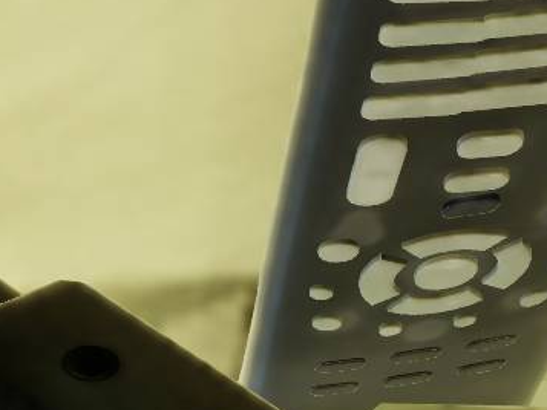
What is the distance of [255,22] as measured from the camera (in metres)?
0.257

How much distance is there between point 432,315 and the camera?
28.6 cm

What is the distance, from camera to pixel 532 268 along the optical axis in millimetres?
277

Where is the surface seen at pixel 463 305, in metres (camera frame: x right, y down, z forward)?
(0.030, 0.016, 0.282)

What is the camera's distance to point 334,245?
25.7 cm

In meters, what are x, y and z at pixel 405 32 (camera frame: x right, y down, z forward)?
(0.016, -0.021, 0.209)

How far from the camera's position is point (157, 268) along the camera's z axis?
0.318m

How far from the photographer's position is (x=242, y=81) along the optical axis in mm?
270

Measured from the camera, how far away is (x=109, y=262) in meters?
0.313

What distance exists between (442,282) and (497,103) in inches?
2.08

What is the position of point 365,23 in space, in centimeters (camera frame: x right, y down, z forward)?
(1.1, -2.2, 20.9)

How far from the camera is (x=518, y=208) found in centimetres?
25.8

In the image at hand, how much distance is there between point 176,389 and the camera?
0.091 m

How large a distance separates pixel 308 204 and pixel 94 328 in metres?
0.154
